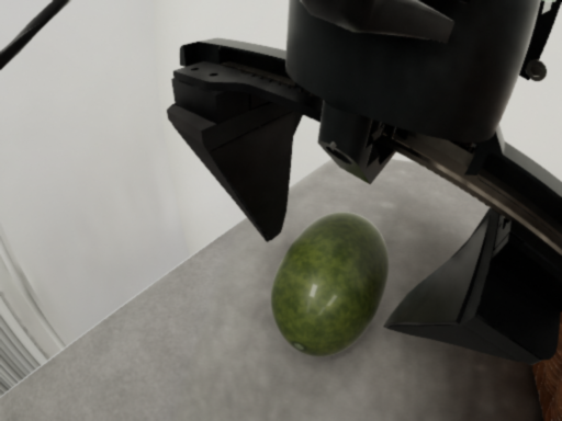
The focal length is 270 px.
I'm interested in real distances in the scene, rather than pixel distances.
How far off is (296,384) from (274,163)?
106mm

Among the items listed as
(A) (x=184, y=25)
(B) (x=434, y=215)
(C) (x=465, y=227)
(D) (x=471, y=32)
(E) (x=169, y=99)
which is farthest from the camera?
(E) (x=169, y=99)

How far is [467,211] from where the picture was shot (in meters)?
0.263

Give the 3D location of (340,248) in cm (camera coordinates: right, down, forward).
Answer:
(2.7, 1.7, 11.9)

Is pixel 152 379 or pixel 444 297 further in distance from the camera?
pixel 152 379

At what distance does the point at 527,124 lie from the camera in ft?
1.005

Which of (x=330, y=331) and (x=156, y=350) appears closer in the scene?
(x=330, y=331)

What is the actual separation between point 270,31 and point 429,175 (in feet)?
1.382

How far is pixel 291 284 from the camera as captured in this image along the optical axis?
112 mm

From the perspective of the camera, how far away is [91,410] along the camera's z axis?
87mm

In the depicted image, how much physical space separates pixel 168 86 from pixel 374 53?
0.807 meters

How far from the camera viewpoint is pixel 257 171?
4.32 inches

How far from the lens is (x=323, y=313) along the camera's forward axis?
103 millimetres

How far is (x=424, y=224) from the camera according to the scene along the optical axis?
0.803 ft

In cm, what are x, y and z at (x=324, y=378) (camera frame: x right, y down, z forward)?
(2.1, 8.3, 11.4)

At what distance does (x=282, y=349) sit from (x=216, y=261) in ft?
0.327

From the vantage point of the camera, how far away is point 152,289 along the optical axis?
0.179 meters

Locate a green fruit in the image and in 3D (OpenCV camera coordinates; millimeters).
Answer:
[334,269], at (23, 25, 111)
